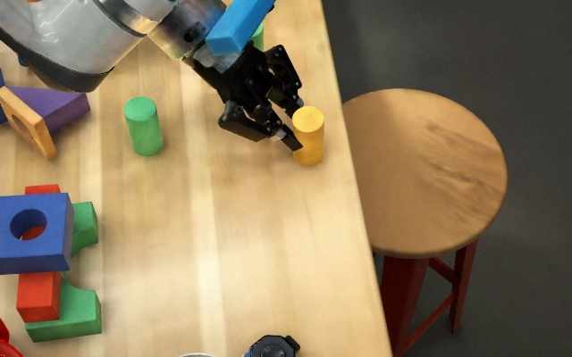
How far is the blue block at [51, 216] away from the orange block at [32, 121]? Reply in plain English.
roughly 16.2 cm
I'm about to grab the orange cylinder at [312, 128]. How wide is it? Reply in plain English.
That'd be about 3.6 cm.
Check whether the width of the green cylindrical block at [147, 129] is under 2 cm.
Nope
